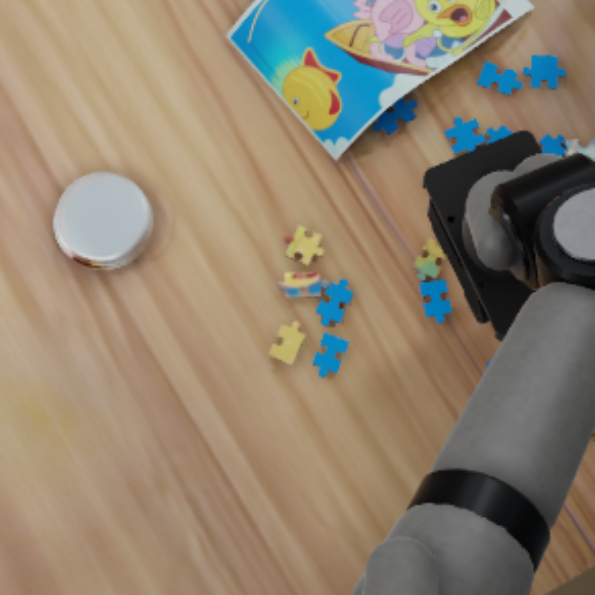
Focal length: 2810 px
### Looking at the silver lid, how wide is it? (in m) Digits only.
0.06

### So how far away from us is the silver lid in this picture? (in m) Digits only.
1.62

